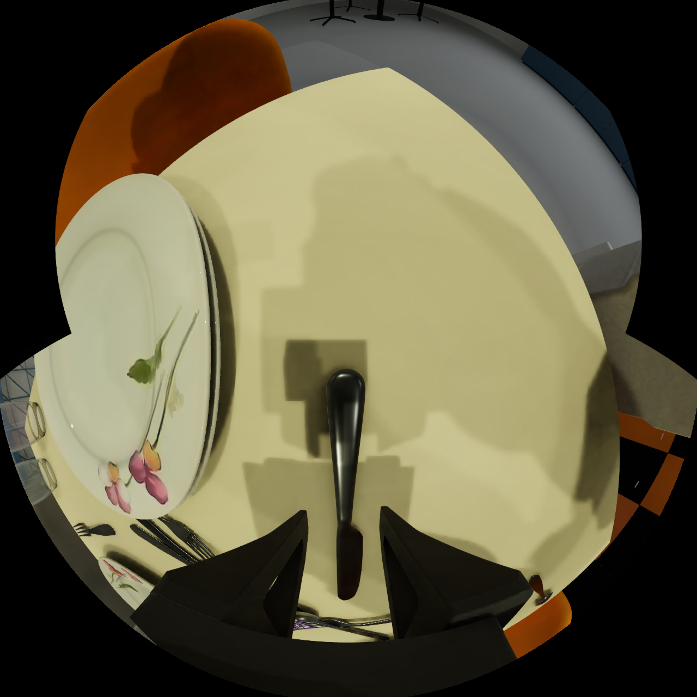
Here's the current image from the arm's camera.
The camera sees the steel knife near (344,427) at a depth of 13 cm.
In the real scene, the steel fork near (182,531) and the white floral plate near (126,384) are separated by 13 cm, point to point.
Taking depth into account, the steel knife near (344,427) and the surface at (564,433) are 18 cm apart.
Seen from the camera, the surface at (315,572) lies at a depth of 14 cm.
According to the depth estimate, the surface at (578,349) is 14 cm from the camera.
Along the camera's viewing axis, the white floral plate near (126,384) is 11 cm out.
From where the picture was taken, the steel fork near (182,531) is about 13 cm away.
